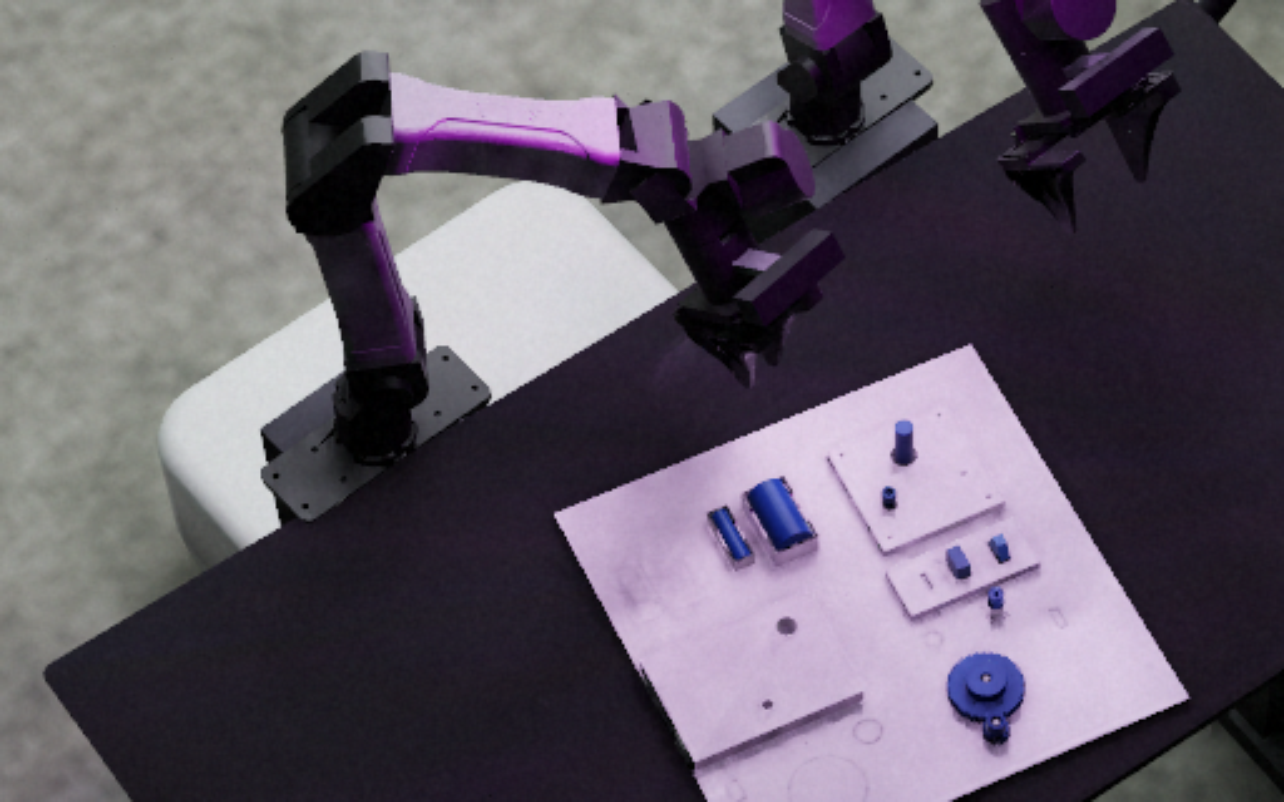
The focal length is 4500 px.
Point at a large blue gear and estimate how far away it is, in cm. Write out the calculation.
Position in the image: (964, 675)
Opposite edges: (948, 693), (1025, 679)
Apparent size = √((1025 - 948)² + (693 - 679)²) = 78 px
Actual size ≈ 6.3 cm
Distance = focal length · actual size / apparent size = 4500 · 6.3 / 78 = 363.5 cm
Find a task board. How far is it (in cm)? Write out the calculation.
Position in the image: (891, 622)
Opposite edges: (652, 701), (1079, 518)
Apparent size = √((1079 - 652)² + (701 - 518)²) = 465 px
Actual size ≈ 38.8 cm
Distance = focal length · actual size / apparent size = 4500 · 38.8 / 465 = 375.5 cm
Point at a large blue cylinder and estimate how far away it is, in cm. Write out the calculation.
Position in the image: (783, 527)
Opposite edges: (760, 482), (794, 543)
Apparent size = √((794 - 760)² + (543 - 482)²) = 70 px
Actual size ≈ 6.0 cm
Distance = focal length · actual size / apparent size = 4500 · 6.0 / 70 = 385.7 cm
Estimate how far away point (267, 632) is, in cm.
366.1
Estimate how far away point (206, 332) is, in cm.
477.1
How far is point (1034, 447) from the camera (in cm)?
371.9
